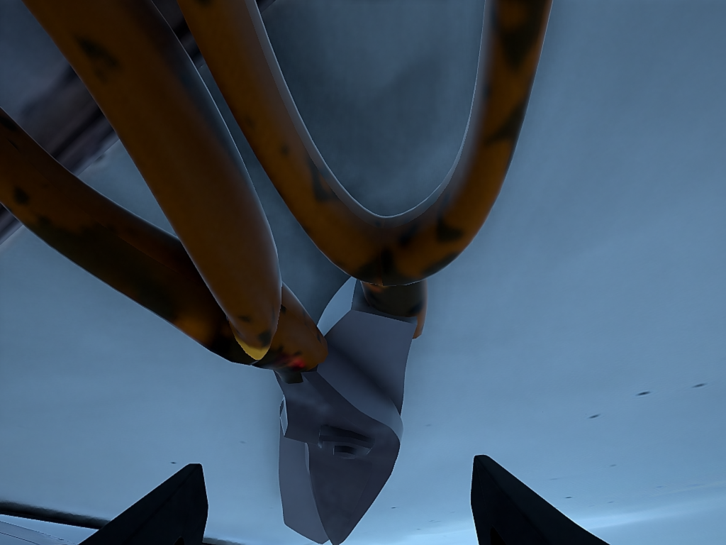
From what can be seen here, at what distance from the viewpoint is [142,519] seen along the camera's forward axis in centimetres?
7.8

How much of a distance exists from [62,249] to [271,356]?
0.04 m

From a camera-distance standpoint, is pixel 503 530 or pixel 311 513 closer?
pixel 503 530

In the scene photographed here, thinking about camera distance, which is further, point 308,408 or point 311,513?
point 311,513

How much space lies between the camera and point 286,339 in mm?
78

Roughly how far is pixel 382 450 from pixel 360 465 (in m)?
0.01

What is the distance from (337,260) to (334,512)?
0.13 meters

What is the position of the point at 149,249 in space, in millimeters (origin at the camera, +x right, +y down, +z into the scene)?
(-33, -4, 72)

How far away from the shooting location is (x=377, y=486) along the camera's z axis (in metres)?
0.14

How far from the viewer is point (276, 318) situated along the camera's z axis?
2.89 inches

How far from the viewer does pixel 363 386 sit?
0.325 ft

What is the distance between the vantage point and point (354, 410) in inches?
3.73

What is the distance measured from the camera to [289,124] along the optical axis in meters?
0.06

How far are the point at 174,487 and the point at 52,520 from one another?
0.619ft

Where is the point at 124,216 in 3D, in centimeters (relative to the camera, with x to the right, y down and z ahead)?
(-3.7, -0.9, 7.2)

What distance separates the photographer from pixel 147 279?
73 millimetres

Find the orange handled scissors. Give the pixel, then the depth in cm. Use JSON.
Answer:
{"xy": [211, 257], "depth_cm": 5.7}

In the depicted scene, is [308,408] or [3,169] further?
[308,408]
